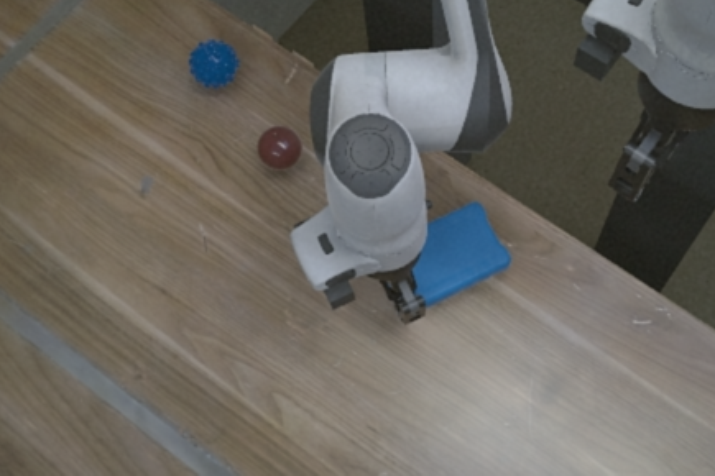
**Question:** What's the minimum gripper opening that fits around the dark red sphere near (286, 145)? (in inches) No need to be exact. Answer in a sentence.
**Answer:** The physical width of the dark red sphere near (286, 145) comes out to 2 in.

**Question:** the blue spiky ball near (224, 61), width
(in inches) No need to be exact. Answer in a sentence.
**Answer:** The true width of the blue spiky ball near (224, 61) is 2 in.

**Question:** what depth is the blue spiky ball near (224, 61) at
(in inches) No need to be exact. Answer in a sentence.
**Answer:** The distance between the lens and the blue spiky ball near (224, 61) is 47 in.

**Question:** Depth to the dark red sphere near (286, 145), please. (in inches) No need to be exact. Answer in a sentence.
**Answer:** The estimated depth of the dark red sphere near (286, 145) from the camera is 45 in.

